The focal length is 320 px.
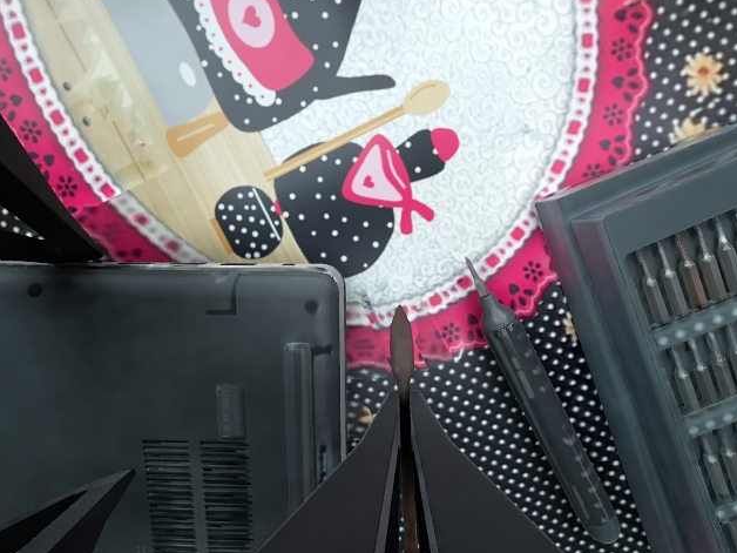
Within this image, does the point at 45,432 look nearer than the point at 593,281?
No

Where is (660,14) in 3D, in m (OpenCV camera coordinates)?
(0.126, -0.112, 0.128)

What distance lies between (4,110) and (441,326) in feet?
0.72

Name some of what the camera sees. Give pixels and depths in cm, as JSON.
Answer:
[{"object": "dark grey screwdriver", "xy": [531, 386], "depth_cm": 13.7}, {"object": "dark grey bit case", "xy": [654, 496], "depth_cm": 13.3}, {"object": "grey laptop", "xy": [130, 267], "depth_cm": 14.4}]

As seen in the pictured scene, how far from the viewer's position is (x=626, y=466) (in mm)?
149

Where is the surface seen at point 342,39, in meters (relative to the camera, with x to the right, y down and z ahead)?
(-0.010, -0.102, 0.141)

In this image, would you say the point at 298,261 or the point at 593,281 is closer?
the point at 593,281

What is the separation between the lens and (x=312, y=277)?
132mm

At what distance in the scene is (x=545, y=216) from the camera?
134mm

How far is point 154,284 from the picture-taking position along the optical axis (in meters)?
0.14

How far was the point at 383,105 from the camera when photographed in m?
0.14

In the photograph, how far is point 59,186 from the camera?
16.1cm

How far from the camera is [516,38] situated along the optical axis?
0.13m

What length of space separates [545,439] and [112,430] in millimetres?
190

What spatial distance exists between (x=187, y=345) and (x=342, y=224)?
8.2 centimetres

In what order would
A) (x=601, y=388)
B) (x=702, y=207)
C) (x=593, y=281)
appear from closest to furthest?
1. (x=702, y=207)
2. (x=593, y=281)
3. (x=601, y=388)

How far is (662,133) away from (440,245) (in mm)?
110

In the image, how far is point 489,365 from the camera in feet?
0.51
